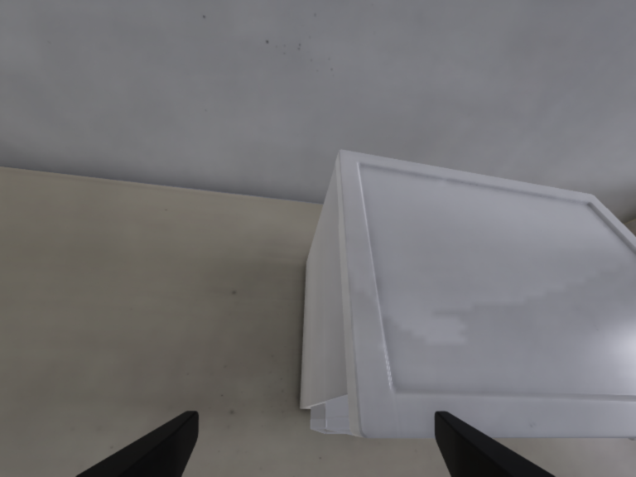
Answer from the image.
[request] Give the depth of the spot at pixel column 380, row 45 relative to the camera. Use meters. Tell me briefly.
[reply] It's 0.320 meters away.
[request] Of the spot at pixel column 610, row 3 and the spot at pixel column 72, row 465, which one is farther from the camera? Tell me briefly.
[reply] The spot at pixel column 610, row 3, by depth.
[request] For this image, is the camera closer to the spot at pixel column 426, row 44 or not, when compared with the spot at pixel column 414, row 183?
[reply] No.
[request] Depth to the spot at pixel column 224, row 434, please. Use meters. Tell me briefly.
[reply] About 0.284 meters.
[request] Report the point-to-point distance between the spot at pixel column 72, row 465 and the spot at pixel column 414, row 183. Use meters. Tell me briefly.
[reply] About 0.464 meters, straight-line.
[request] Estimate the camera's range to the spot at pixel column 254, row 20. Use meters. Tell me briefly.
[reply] 0.297 meters or so.
